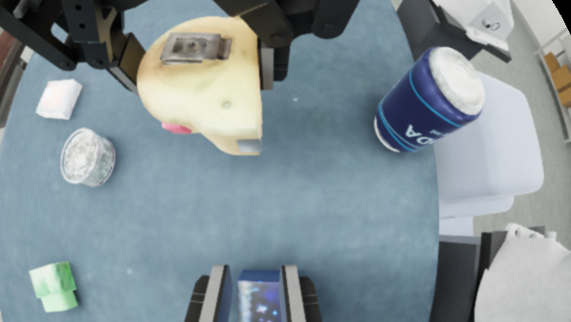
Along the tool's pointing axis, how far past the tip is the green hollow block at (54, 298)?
23 millimeters
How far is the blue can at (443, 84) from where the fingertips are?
166 millimeters
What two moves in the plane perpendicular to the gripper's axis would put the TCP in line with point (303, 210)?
40 millimeters to the right / 32 millimeters down
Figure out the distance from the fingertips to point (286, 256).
113 millimeters
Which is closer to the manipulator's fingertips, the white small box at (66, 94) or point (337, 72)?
Point (337, 72)
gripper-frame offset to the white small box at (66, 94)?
261 millimeters to the left / 93 millimeters up / 179 millimeters forward
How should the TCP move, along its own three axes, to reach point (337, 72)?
86 millimeters to the right / 91 millimeters up / 199 millimeters forward
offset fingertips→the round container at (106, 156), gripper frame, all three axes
164 millimeters to the left / 17 millimeters up / 131 millimeters forward
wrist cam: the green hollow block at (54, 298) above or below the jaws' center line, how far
114 millimeters down
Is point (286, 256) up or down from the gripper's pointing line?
Down
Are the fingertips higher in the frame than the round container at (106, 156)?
No
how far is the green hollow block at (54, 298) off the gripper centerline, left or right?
245 millimeters to the left
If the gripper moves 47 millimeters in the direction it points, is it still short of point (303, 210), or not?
Yes
